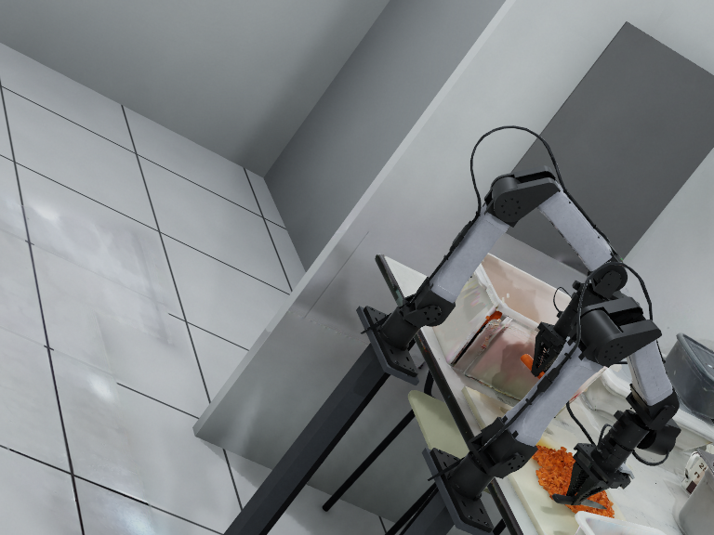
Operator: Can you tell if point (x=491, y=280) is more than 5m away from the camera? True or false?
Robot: False
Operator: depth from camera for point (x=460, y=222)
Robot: 4.7m
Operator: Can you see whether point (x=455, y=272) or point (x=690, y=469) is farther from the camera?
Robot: Point (x=690, y=469)
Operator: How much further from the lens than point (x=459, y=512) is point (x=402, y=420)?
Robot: 1.5m
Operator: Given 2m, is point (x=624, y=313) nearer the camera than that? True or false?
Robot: False
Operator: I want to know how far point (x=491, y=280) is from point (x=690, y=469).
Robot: 0.7m
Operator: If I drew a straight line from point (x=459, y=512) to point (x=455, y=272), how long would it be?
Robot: 0.6m
